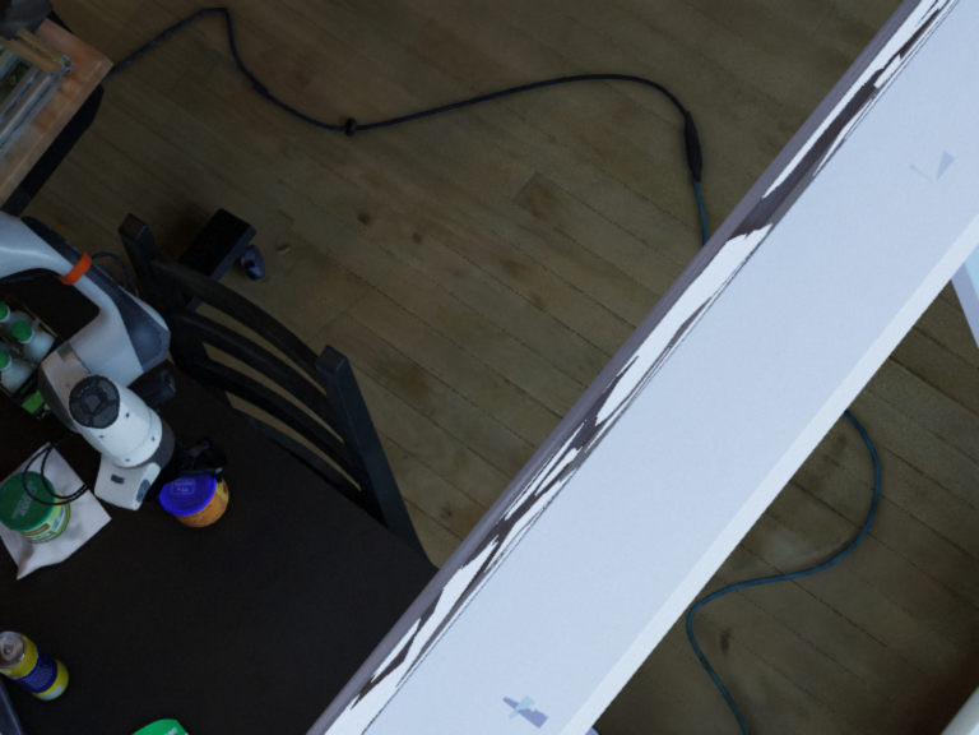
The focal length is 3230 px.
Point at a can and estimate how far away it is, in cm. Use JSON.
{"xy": [198, 521], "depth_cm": 446.2}
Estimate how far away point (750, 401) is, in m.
2.907
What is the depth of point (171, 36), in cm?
571.5
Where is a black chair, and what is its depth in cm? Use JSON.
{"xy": [143, 254], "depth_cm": 437.9}
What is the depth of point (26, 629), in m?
4.507
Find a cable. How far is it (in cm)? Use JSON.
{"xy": [691, 148], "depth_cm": 531.1}
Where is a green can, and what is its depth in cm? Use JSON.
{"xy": [56, 530], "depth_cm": 453.4}
